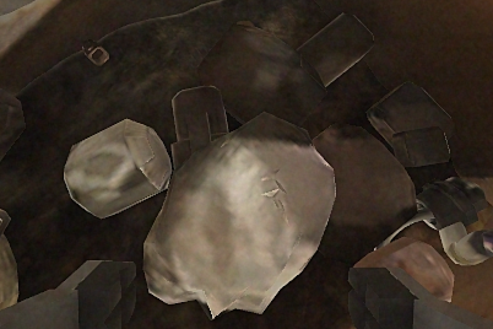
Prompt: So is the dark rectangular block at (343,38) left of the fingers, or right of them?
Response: right

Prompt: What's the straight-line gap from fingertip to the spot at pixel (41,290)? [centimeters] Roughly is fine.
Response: 10

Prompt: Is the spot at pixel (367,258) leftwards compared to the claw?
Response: nope

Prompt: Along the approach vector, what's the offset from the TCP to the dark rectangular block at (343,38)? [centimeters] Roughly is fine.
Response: 9

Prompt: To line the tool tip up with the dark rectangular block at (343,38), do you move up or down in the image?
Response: up

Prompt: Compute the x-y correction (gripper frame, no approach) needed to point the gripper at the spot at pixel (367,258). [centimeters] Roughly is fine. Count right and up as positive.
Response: (7, -2)

